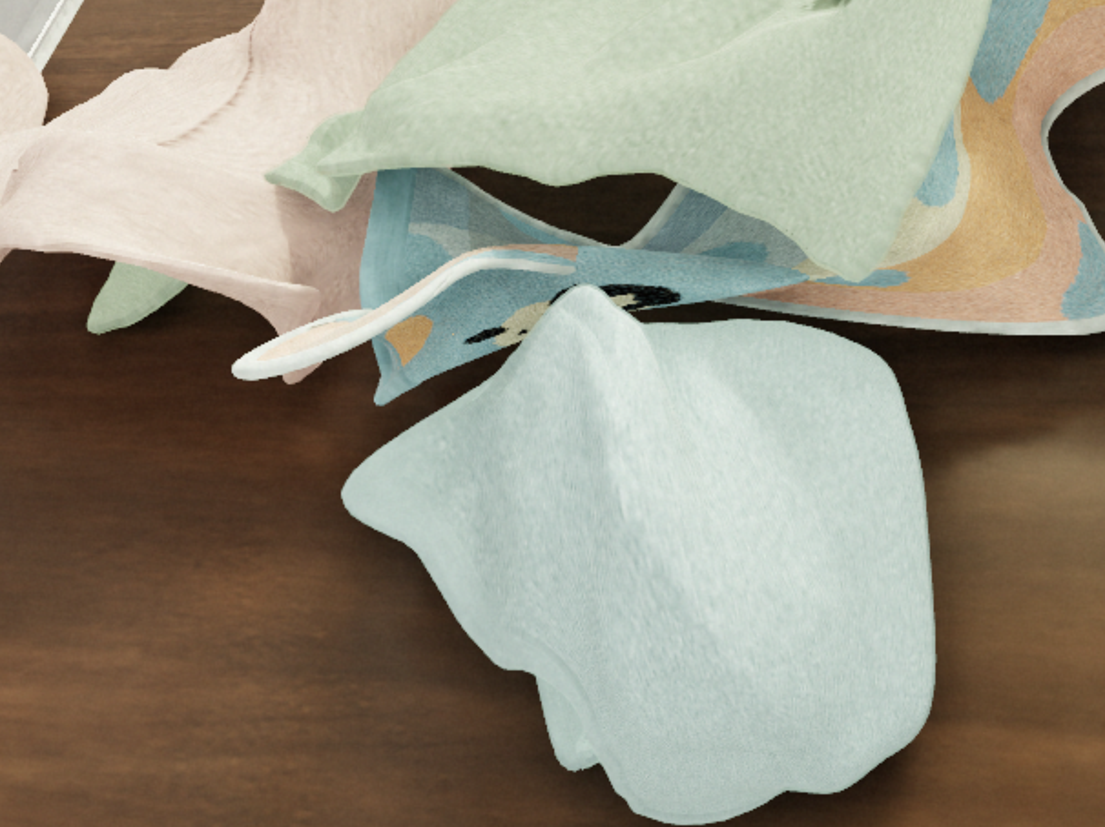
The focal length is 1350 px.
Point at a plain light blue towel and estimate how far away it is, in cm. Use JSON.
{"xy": [624, 470], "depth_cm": 20.1}
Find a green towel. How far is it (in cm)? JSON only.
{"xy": [721, 88], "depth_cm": 24.5}
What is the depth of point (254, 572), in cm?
30.3
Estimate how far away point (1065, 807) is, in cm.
25.3
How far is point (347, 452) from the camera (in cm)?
32.1
